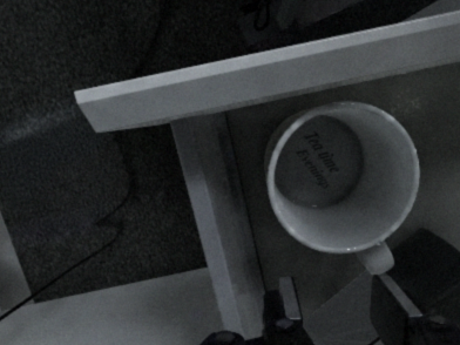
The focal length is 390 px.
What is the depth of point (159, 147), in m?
1.00
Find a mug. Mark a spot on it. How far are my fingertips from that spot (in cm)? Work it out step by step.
Where the fingertips would meet: at (332, 297), depth: about 16.7 cm
Mug: at (347, 170), depth: about 31.9 cm
Ahead = object depth - fingertip depth = 31.9 - 16.7 = 15.2 cm
Right of the fingertips: about 3.7 cm
Down from the fingertips: about -6.9 cm
Straight-line distance = sqrt(ahead^2 + right^2 + down^2) = sqrt(15.2^2 + 3.7^2 + (-6.9)^2) = 17.1 cm
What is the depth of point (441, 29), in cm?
18.0
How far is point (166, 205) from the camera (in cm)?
103.3
